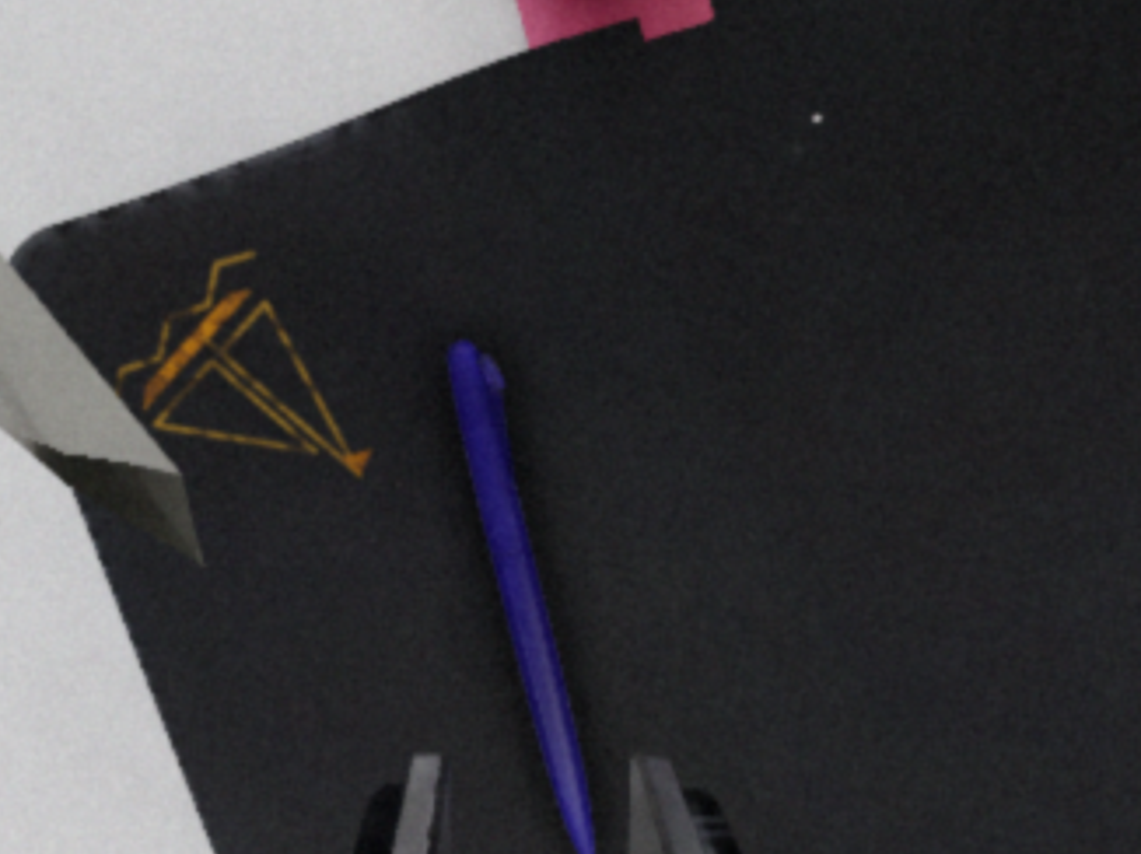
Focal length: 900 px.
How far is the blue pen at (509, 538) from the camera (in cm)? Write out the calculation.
Real size ≈ 13.3 cm
Opposite edges: (468, 339), (574, 850)
Size in the image = sqrt((574 - 468)^2 + (850 - 339)^2) = 522 px
Distance from the camera = focal length * real size / size in the image = 900 * 13.3 / 522 = 22.9 cm
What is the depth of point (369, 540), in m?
0.23
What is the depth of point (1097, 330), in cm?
22.5
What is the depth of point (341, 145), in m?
0.22
